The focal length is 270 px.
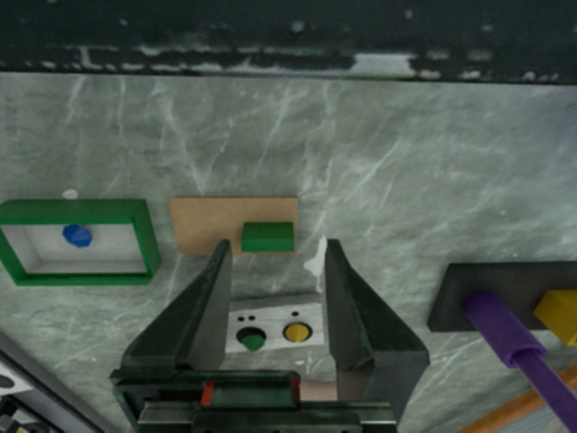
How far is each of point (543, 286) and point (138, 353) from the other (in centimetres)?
28.1

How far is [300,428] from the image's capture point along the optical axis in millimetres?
78

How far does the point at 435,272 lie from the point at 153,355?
0.208 meters

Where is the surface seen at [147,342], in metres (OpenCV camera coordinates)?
(-0.051, 0.046, 0.097)

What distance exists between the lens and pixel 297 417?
0.260ft

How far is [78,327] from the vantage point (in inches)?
9.34

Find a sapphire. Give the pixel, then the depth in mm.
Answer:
(75, 235), 176 mm

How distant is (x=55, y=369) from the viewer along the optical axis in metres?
0.266

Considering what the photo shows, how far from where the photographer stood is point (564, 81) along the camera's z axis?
15.4cm

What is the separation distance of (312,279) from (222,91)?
0.150 m

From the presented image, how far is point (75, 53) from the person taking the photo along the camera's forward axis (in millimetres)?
136

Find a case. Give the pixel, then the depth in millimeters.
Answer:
[114, 235], 188 millimeters

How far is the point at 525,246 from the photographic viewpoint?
21.2 centimetres

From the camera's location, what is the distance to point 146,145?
0.162 m

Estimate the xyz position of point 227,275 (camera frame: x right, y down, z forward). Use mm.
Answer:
(-34, 33, 150)

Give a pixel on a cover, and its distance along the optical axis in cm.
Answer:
[276,213], 18.5 cm

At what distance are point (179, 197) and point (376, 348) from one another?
0.142m

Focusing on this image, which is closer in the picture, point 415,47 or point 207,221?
point 415,47

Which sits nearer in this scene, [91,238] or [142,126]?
[142,126]

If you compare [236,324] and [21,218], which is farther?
[236,324]
